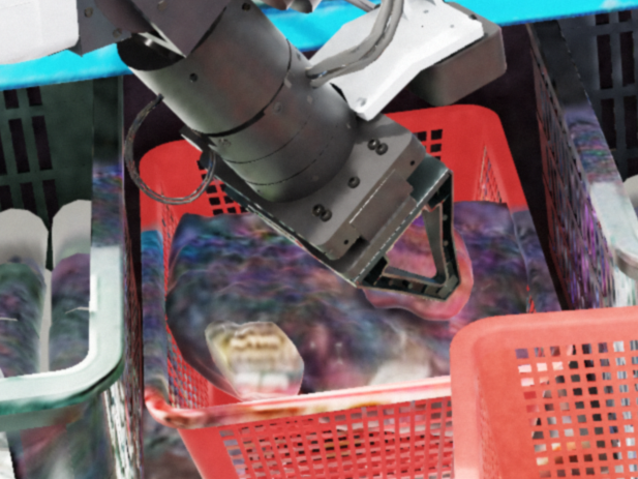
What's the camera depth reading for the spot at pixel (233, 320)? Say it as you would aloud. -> One hundred thirty-seven centimetres
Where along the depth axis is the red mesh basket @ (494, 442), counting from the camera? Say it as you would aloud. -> One hundred sixteen centimetres
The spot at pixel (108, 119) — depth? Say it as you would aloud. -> One hundred thirty-four centimetres
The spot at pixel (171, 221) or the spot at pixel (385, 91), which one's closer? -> The spot at pixel (385, 91)
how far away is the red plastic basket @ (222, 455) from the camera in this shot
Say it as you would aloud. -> One hundred thirty-four centimetres
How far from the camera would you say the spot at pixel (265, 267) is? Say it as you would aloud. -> One hundred forty-two centimetres
